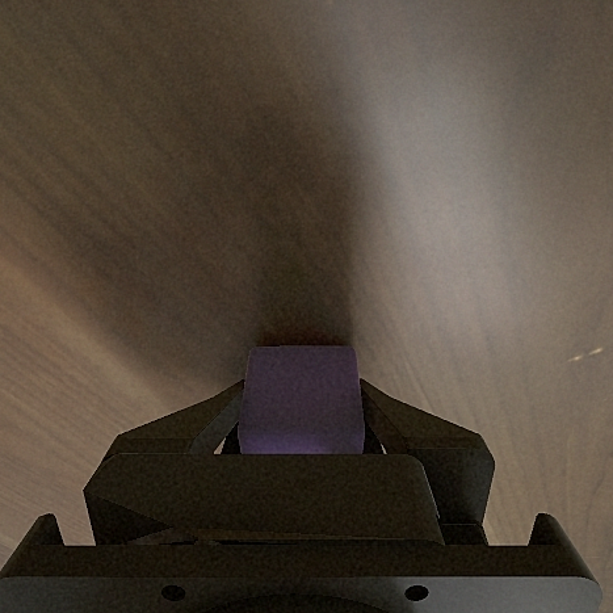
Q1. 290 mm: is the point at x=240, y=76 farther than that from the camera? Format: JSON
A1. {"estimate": false}

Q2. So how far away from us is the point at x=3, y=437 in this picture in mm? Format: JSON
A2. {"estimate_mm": 215}

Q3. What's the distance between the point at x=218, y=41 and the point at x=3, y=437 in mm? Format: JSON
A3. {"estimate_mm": 208}

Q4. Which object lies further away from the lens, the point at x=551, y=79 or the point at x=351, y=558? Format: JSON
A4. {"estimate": "point at x=551, y=79"}

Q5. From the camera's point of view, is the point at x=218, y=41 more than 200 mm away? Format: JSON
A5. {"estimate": false}

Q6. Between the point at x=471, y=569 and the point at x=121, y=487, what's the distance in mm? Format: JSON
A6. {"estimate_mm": 67}

